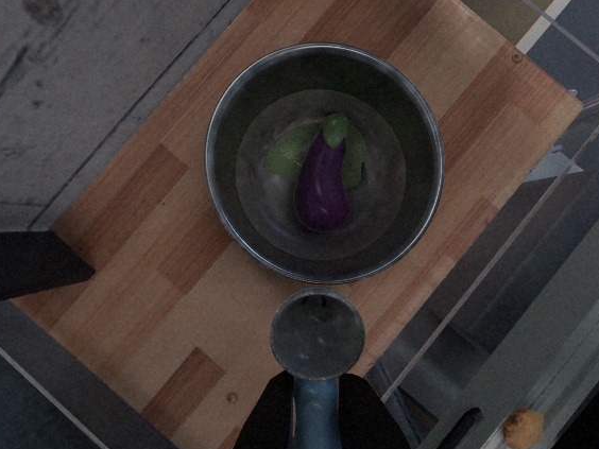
(1) Tell me the distance between the purple brinjal @ <324, 177> and pixel <251, 430>.
(A) 11.5 centimetres
(B) 5.7 centimetres
Solution: (A)
(2) Please tell me whether the stainless steel pan @ <359, 87> or pixel <344, 366> is farther from the camera.
(A) pixel <344, 366>
(B) the stainless steel pan @ <359, 87>
Solution: (B)
(3) Depth estimate for the purple brinjal @ <324, 177>, please.
(A) 137.7 centimetres
(B) 62.9 centimetres
(C) 28.7 centimetres
(D) 13.1 centimetres
Solution: (D)
(4) Can you measure pixel <394, 127> to pixel <279, 417>?
(A) 14.7 centimetres
(B) 3.8 centimetres
(C) 7.5 centimetres
(D) 29.1 centimetres
Solution: (A)
(5) Which object, pixel <261, 141> or pixel <279, 417>, has more distance to the camera?
(A) pixel <261, 141>
(B) pixel <279, 417>
Solution: (A)
